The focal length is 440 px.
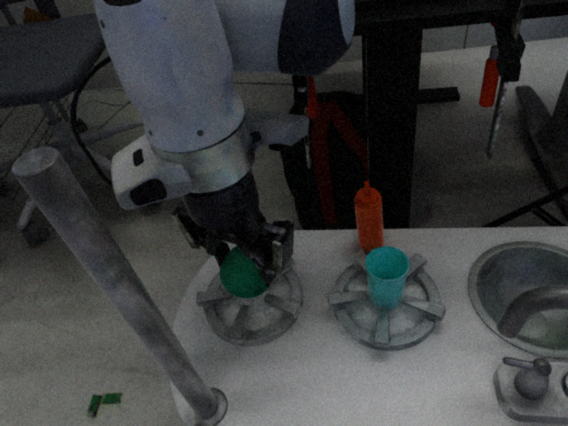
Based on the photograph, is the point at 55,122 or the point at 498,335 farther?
the point at 55,122

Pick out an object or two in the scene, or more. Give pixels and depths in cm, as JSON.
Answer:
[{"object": "orange bottle", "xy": [374, 224], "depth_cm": 57.5}, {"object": "teal cup", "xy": [391, 275], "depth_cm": 54.0}, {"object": "green ball", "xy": [246, 285], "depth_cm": 51.1}, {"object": "faucet handle", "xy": [537, 379], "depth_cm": 41.5}, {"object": "sink faucet", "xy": [507, 329], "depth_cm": 39.8}]

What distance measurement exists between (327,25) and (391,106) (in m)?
0.40

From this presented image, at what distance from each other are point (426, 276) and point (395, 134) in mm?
287

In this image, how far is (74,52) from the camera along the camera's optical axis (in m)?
1.19

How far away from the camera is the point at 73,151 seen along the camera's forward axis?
1.45m

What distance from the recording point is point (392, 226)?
908mm

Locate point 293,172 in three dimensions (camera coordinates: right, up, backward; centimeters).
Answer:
(2.3, 10.0, -108.6)

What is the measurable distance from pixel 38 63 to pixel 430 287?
1.15 m

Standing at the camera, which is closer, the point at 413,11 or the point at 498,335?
the point at 498,335

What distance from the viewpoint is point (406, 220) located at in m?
0.89

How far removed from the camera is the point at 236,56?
375 millimetres

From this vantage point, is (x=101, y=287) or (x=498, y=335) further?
(x=498, y=335)

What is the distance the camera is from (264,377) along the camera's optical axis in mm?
505

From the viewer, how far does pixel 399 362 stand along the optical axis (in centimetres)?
49.5

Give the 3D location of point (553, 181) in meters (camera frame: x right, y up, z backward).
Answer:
(0.753, 0.088, -1.224)

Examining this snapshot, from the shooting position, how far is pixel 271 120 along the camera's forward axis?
1.439 feet

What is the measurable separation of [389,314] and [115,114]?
5.560 feet
